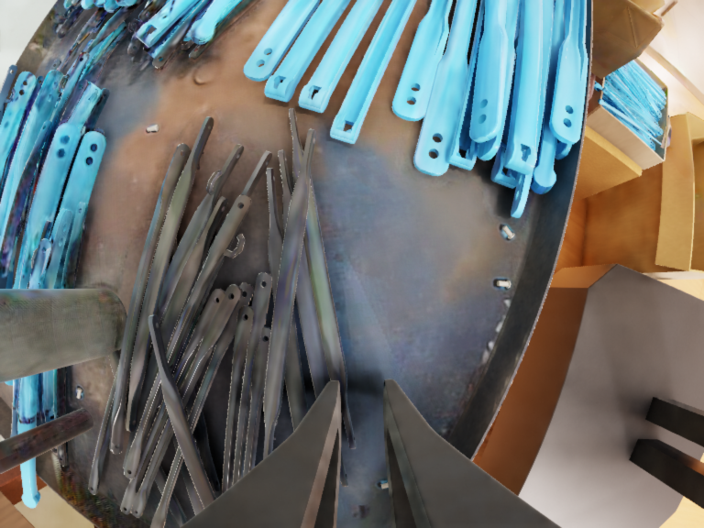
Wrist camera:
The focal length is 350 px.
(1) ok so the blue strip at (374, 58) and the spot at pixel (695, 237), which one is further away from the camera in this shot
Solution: the spot at pixel (695, 237)
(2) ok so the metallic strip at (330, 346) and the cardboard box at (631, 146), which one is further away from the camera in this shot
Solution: the cardboard box
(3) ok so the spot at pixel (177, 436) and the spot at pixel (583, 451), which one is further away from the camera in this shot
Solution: the spot at pixel (583, 451)
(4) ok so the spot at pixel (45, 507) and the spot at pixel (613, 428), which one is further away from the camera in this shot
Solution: the spot at pixel (613, 428)
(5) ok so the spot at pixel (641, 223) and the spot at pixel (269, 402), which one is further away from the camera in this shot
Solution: the spot at pixel (641, 223)
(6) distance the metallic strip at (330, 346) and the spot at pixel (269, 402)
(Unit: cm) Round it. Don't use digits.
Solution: three centimetres
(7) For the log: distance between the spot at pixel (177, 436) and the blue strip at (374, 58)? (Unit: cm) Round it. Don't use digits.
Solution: fifteen centimetres
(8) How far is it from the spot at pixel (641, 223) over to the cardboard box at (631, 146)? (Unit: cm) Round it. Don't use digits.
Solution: twenty centimetres
